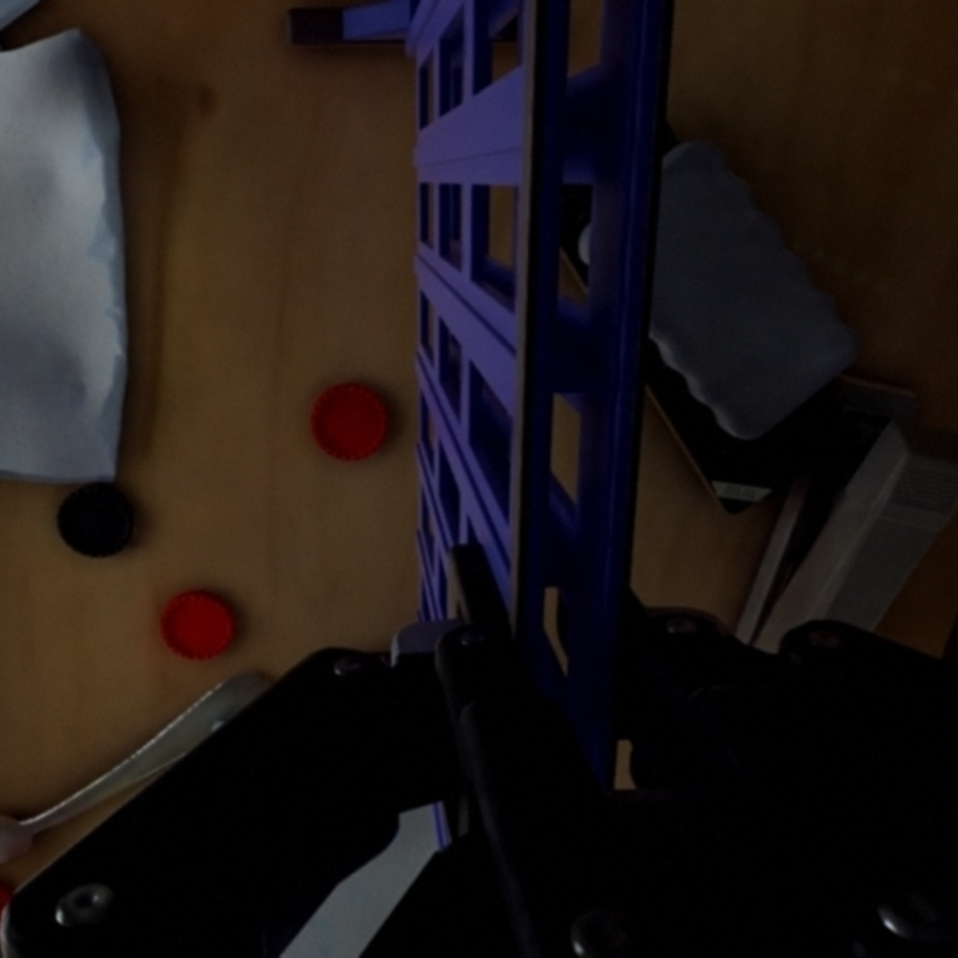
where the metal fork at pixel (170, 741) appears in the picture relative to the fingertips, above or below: below
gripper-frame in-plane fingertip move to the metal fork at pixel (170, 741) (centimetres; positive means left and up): [12, -17]
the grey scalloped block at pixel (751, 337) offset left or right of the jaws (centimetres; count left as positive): -12
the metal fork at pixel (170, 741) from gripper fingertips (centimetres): 29
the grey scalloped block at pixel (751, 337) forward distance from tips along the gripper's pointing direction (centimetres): 16
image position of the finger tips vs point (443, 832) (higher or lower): higher
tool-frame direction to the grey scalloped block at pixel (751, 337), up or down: up
